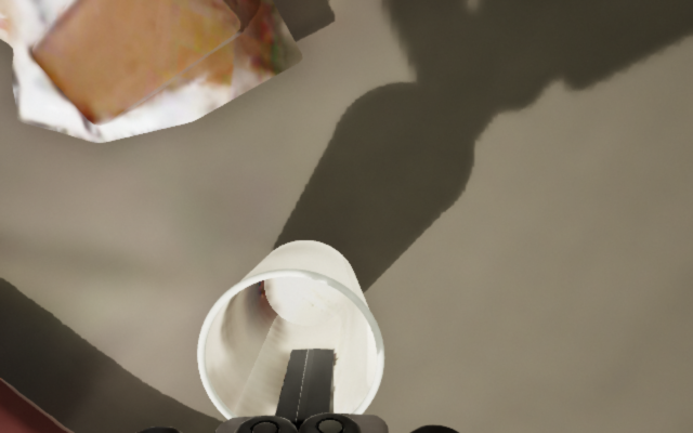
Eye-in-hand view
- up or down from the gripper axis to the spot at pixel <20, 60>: up
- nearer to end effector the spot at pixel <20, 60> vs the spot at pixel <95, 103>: the spot at pixel <95, 103>
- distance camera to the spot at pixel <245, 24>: 19 cm
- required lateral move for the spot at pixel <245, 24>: left
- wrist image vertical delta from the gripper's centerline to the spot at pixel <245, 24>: up: 10 cm
